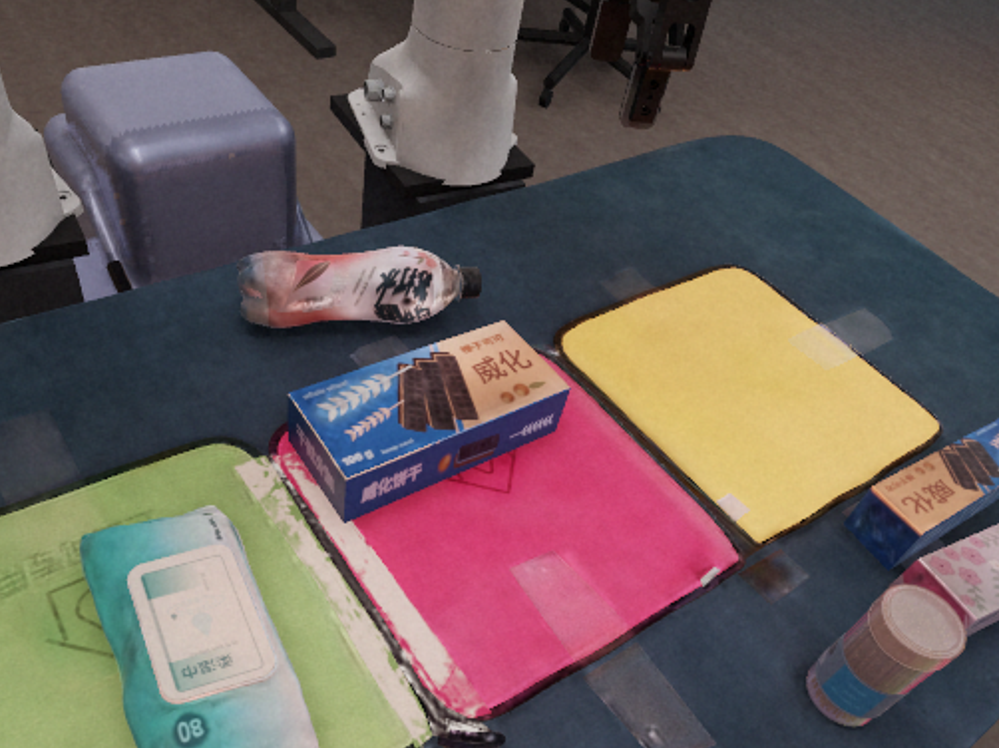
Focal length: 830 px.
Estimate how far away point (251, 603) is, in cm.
51.6
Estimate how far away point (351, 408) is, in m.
0.618
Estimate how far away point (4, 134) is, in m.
0.686
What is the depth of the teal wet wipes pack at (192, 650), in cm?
47.6
